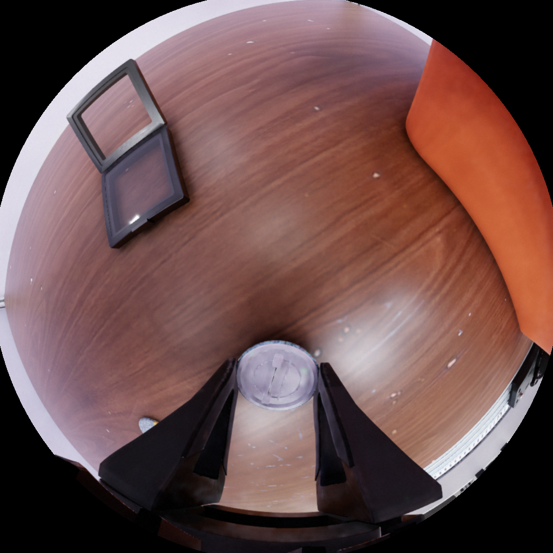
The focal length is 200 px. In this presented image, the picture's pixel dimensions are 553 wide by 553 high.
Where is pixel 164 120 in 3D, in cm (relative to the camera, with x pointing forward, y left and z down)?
(9.3, 8.1, -11.3)

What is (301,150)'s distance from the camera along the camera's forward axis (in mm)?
102

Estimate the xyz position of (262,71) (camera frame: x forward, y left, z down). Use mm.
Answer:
(98, 12, -170)

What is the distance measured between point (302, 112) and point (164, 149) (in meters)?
0.10

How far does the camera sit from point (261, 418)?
4.45 inches

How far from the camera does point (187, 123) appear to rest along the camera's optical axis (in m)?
0.10

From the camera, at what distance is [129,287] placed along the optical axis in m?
0.11

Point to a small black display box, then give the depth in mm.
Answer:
[136, 142], 95 mm

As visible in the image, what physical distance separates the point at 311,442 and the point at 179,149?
237 mm

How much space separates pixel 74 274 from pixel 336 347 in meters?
0.23

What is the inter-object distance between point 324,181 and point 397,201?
0.05m

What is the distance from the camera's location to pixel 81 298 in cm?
11.4

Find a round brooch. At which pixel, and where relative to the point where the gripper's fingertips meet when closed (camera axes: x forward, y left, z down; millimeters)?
(274, 368), offset (-2, 1, -3)

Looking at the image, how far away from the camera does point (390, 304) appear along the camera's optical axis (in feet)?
0.35

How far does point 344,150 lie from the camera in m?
0.10

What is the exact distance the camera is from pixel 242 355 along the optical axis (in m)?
0.09
